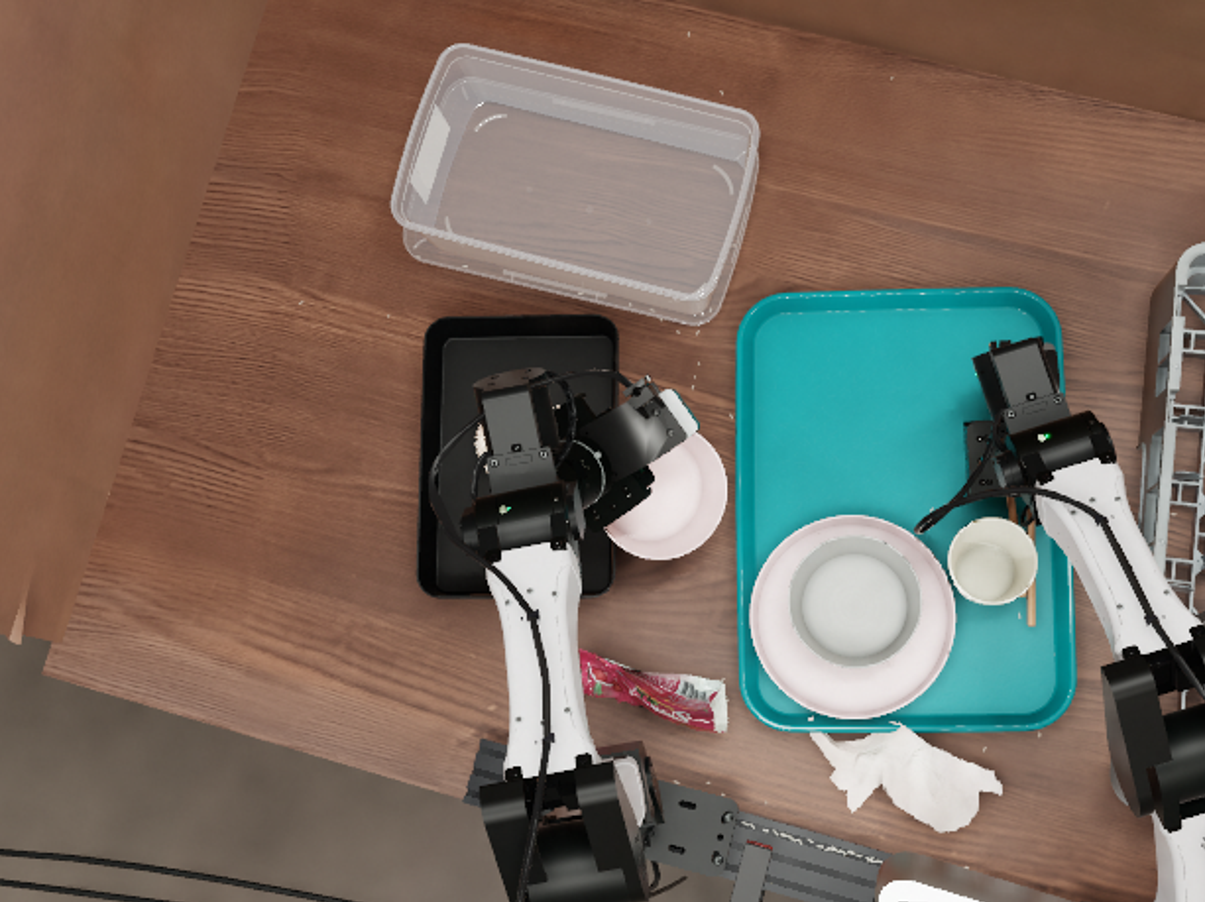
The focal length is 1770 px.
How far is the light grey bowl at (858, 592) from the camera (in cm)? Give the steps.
Actual size ~ 11.9 cm
Edge pixels: (855, 534), (855, 667)
Size in the image = 667 - 534 = 133 px
Depth = focal length * actual size / size in the image = 1770 * 11.9 / 133 = 158.4 cm
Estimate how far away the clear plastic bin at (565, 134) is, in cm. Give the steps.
Actual size ~ 32.3 cm
Edge pixels: (409, 135), (740, 218)
Size in the image = sqrt((740 - 409)**2 + (218 - 135)**2) = 341 px
Depth = focal length * actual size / size in the image = 1770 * 32.3 / 341 = 167.7 cm
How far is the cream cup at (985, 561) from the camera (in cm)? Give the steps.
Actual size ~ 7.9 cm
Edge pixels: (947, 561), (1037, 561)
Size in the image = 1037 - 947 = 90 px
Depth = focal length * actual size / size in the image = 1770 * 7.9 / 90 = 155.4 cm
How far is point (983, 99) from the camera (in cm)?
170.6
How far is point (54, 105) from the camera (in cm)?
144.2
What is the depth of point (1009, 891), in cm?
68.9
